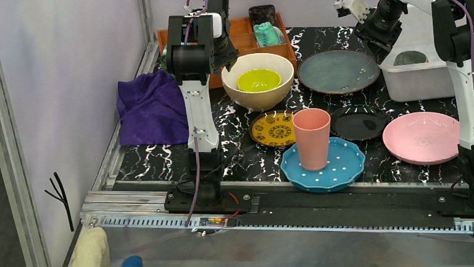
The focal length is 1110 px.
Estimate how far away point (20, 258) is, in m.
3.624
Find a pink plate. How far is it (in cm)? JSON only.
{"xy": [419, 137], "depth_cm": 268.3}
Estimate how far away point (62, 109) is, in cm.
249.3
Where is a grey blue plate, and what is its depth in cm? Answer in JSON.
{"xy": [355, 72], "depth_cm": 293.8}
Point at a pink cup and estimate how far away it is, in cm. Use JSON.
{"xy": [313, 138], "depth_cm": 253.3}
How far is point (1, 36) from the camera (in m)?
2.122
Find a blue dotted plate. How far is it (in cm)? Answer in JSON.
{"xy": [327, 177], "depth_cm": 258.1}
